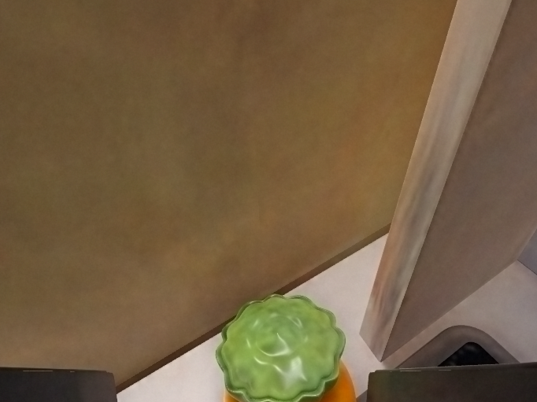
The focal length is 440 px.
the spot at pixel column 368, row 145 camera distance	0.145 metres.
the spot at pixel column 115, row 154 camera distance	0.091 metres.
the spot at pixel column 208, row 58 camera distance	0.090 metres.
the spot at pixel column 208, row 58 offset above or below gripper aim (wrist camera)	Up by 0.069 metres.
vertical end effector jog to the spot at pixel column 368, row 145 in wrist frame	Up by 0.039 metres.
end effector line-up move for the spot at pixel column 115, row 154	Left by 0.026 metres / up by 0.050 metres.
the spot at pixel column 208, row 58 left/right from fingers	Left by 0.007 metres.
